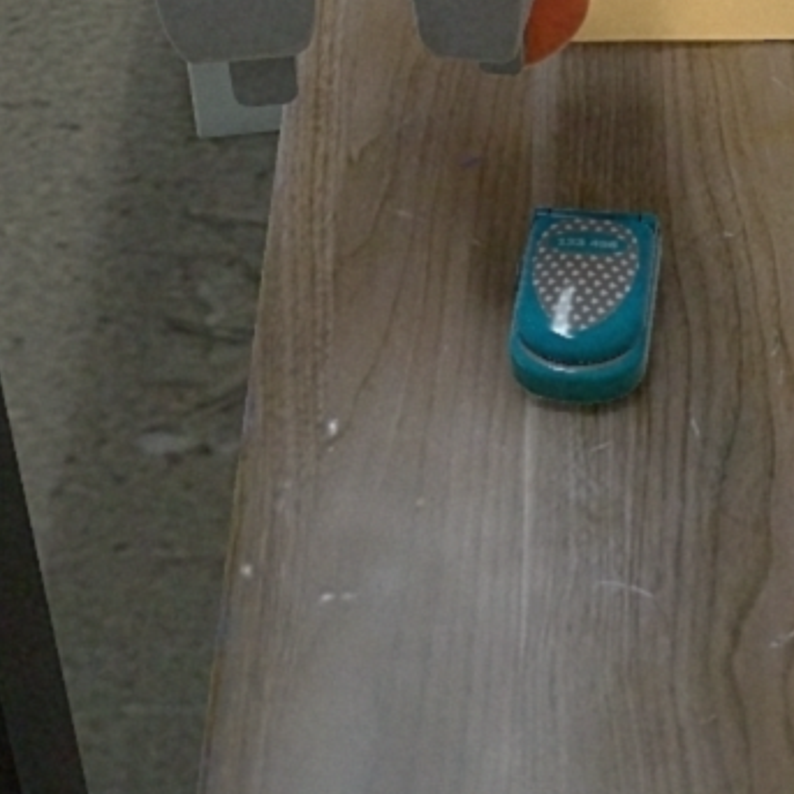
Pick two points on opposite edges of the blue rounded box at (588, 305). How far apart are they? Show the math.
Physical span ~ 5.3 cm
Endpoints: (516, 300), (652, 311)
Span in pixels = sqrt((652 - 516)**2 + (311 - 300)**2) = 136 px
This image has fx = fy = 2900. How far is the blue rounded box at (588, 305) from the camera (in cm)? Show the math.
Depth = focal length * physical span / span in pixels = 2900 * 5.3 / 136 = 113.0 cm
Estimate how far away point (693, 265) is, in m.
1.162
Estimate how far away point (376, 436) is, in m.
1.109
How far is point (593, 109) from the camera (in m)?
1.245
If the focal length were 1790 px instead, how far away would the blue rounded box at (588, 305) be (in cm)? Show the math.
Depth = focal length * physical span / span in pixels = 1790 * 5.3 / 136 = 69.8 cm
